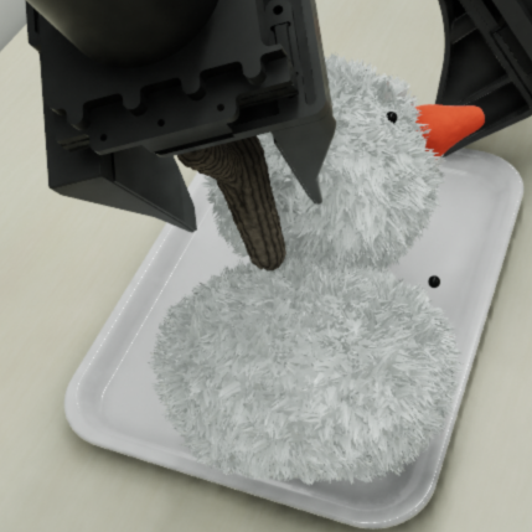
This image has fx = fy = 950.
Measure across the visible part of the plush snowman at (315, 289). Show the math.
True span ≈ 17.4 cm
Edges: (289, 479), (347, 63)
Apparent span = sqrt((347 - 289)^2 + (479 - 63)^2) = 420 px
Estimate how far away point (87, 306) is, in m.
0.555
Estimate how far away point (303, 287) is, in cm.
36.6
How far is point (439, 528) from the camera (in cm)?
44.5
